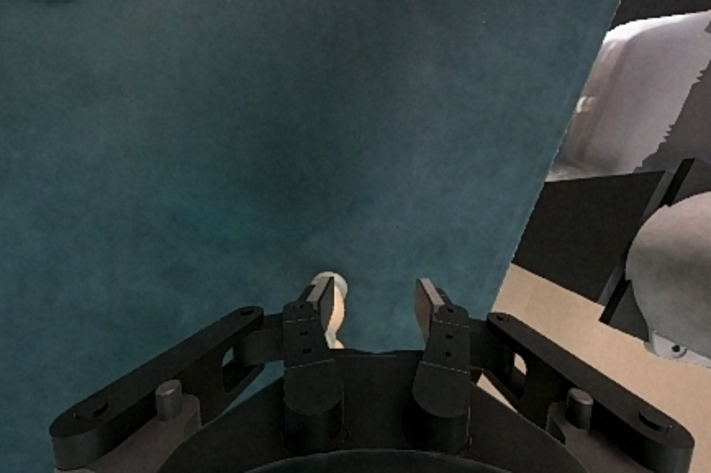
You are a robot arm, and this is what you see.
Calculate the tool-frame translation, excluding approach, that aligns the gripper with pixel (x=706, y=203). The in-plane displacement from the gripper axis to pixel (x=706, y=203) amounts to 11.1 inches to the right and 1.9 inches up.
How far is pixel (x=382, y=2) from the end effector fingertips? My estimate: 9.6 inches.
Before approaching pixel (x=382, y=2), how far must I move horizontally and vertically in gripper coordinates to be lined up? The gripper should go 0.3 inches to the right and 8.7 inches up.
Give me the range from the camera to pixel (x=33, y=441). 10.4 inches.
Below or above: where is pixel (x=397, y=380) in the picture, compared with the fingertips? In the picture, pixel (x=397, y=380) is below the fingertips.
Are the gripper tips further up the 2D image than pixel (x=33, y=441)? Yes.
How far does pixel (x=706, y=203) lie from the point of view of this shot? 8.8 inches from the camera.
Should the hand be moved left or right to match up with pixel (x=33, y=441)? Left, as far as I can tell.
